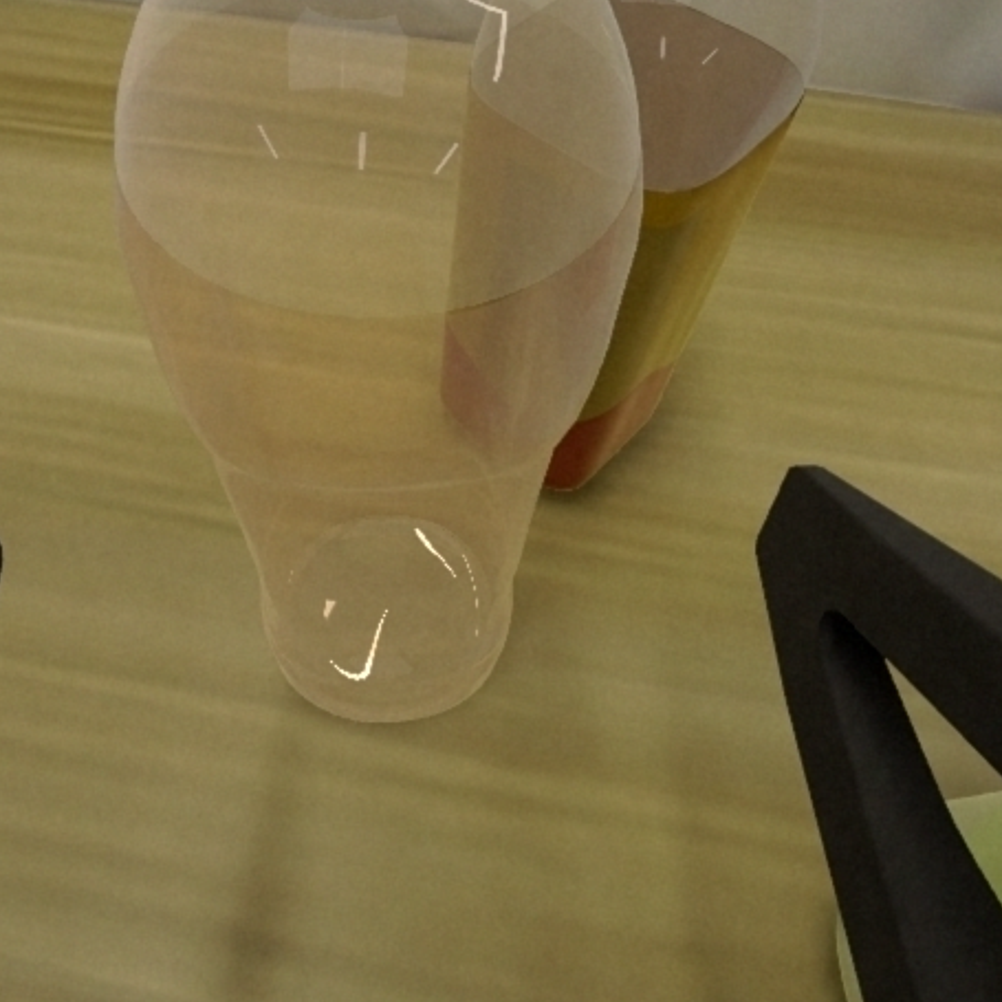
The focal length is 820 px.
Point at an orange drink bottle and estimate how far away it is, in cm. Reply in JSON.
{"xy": [280, 137], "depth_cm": 6.9}
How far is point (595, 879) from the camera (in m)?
0.194
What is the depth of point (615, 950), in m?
0.187
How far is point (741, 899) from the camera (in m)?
0.192
